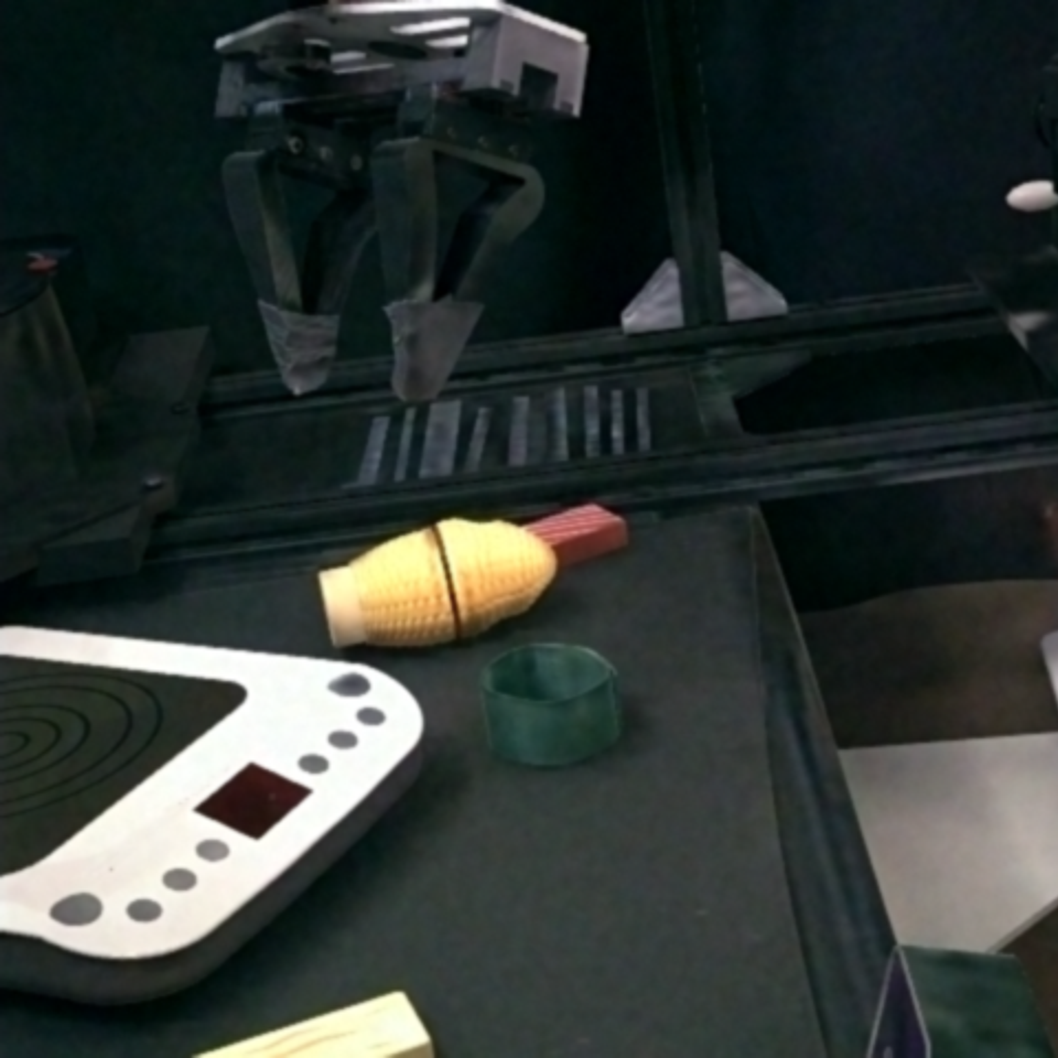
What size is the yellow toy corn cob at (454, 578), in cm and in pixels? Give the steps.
Real size ~ 8.0 cm
Opposite edges: (326, 611), (555, 553)
Apparent size = sqrt((555 - 326)**2 + (611 - 553)**2) = 236 px
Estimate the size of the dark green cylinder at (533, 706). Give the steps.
Real size ~ 4.1 cm
Opposite edges: (485, 715), (619, 692)
Apparent size = sqrt((619 - 485)**2 + (715 - 692)**2) = 136 px
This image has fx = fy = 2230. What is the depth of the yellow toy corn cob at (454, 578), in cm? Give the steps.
Distance = focal length * real size / apparent size = 2230 * 8.0 / 236 = 75.6 cm
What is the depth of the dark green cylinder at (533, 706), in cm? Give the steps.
Distance = focal length * real size / apparent size = 2230 * 4.1 / 136 = 67.2 cm
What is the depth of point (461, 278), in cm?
69.4
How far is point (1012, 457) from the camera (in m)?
0.860
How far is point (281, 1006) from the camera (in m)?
0.565
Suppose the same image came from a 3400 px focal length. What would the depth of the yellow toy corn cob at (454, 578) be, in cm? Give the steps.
Distance = focal length * real size / apparent size = 3400 * 8.0 / 236 = 115.3 cm
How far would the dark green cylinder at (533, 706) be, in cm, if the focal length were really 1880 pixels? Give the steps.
Distance = focal length * real size / apparent size = 1880 * 4.1 / 136 = 56.7 cm
